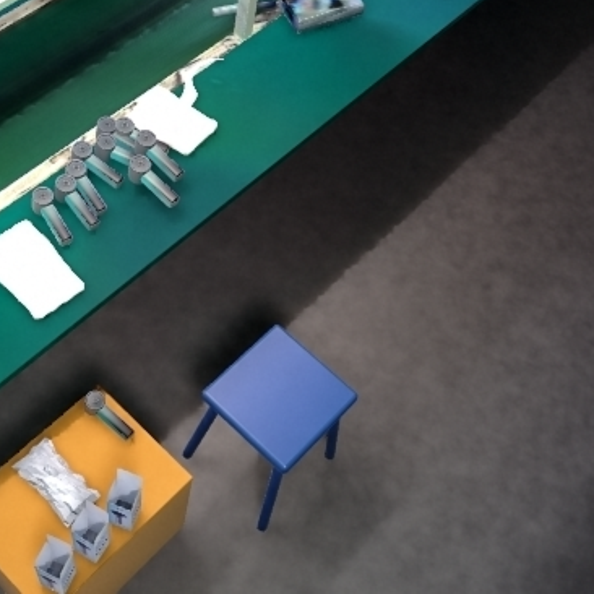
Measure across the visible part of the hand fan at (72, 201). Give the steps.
Actual span ≈ 14.7 cm
Edge pixels: (58, 177), (89, 230)
Apparent span = √((89 - 58)² + (230 - 177)²) = 61 px
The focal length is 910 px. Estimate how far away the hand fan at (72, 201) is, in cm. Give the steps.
Depth = focal length × actual span / apparent span = 910 × 14.7 / 61 = 219.3 cm
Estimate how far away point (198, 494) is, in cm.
261.0
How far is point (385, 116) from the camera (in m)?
3.43
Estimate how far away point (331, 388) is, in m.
2.32
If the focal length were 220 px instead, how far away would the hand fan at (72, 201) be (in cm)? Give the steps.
Depth = focal length × actual span / apparent span = 220 × 14.7 / 61 = 53.0 cm
